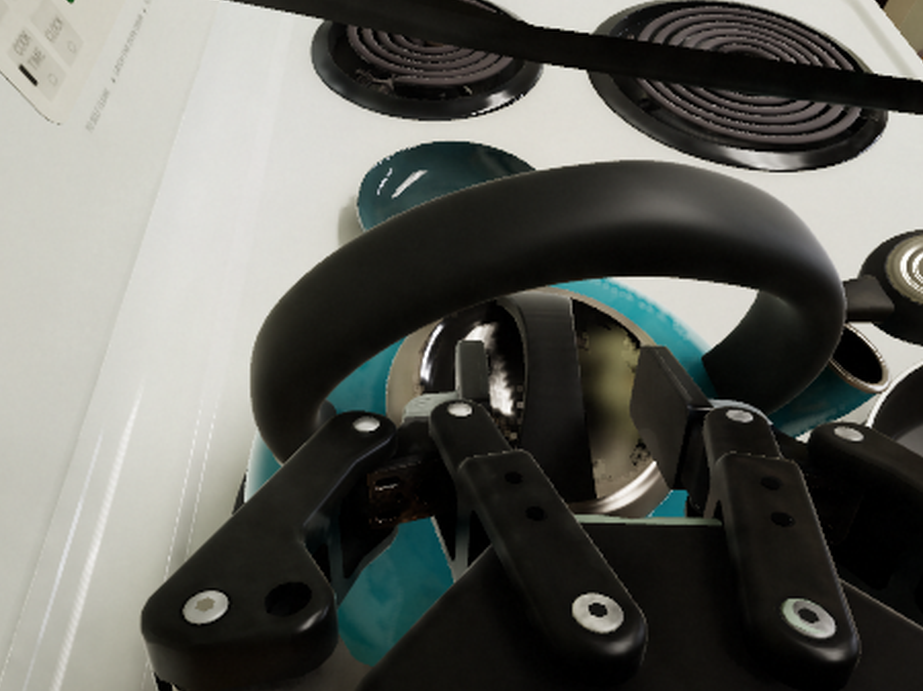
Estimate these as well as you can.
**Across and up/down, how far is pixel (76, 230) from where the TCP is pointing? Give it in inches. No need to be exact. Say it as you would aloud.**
Left six inches and up one inch.

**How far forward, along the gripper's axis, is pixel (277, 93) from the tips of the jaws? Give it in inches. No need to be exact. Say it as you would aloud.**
Fifteen inches.

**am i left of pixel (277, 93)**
No.

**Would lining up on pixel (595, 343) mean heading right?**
Yes.

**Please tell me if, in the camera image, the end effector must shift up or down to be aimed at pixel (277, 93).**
Up.

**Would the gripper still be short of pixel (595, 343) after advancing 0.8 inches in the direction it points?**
Yes.

